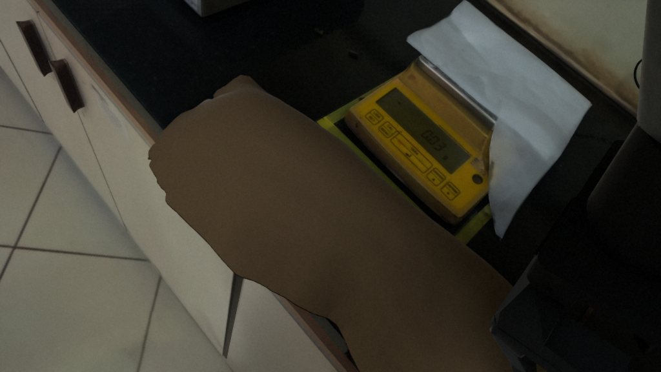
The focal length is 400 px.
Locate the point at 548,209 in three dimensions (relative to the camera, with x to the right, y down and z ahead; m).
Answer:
(0.255, 0.028, 0.472)

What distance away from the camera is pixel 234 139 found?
1.132 feet

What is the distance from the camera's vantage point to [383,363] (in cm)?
31.5

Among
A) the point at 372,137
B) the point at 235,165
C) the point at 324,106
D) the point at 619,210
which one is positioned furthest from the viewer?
the point at 324,106

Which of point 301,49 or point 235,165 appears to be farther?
point 301,49

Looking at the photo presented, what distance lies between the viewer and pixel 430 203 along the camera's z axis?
1.350ft

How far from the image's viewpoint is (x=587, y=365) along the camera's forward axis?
150 millimetres

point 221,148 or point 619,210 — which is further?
point 221,148

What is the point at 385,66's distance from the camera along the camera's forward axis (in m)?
0.532

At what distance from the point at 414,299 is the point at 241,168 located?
0.173 metres

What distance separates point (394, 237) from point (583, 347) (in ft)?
0.564

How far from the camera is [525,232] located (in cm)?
44.5

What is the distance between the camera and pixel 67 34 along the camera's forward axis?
0.521m

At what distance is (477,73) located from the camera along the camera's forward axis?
1.464ft

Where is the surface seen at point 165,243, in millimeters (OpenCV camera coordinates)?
(-327, 114, 799)

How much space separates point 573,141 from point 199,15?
0.509m

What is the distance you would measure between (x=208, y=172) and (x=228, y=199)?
31 mm
